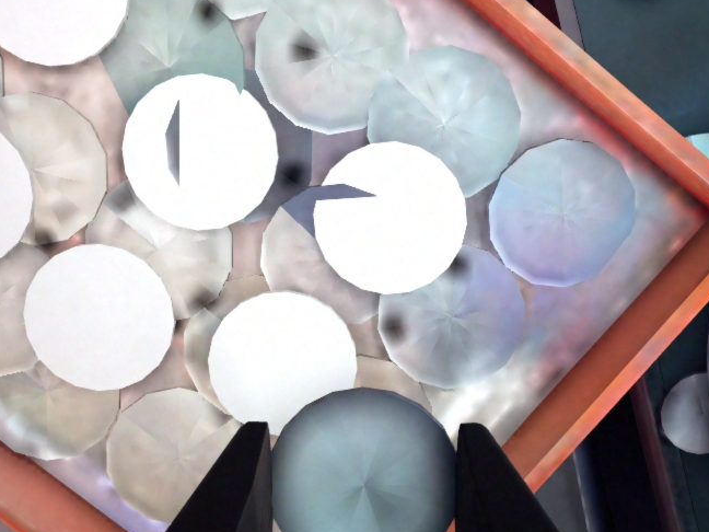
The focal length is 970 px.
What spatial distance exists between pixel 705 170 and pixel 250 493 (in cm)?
9.2

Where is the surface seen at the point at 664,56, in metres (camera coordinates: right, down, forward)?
(0.081, -0.055, 0.252)

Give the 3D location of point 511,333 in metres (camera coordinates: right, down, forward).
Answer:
(0.028, 0.012, 0.171)

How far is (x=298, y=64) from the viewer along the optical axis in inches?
6.42

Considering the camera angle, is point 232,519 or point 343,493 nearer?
point 232,519

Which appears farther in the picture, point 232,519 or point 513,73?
point 513,73

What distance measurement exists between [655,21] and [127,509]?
17.7 cm

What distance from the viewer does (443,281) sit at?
16.9 cm

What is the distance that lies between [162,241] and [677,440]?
167 millimetres

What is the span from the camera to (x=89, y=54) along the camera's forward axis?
0.531 ft

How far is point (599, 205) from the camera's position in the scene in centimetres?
16.7

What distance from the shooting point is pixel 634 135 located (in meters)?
0.161

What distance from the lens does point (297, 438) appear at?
0.125 meters

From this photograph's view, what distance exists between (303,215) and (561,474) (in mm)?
185

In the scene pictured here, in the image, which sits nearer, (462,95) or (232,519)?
(232,519)

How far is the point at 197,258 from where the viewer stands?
6.64 inches

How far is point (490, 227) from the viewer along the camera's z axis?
0.546 feet
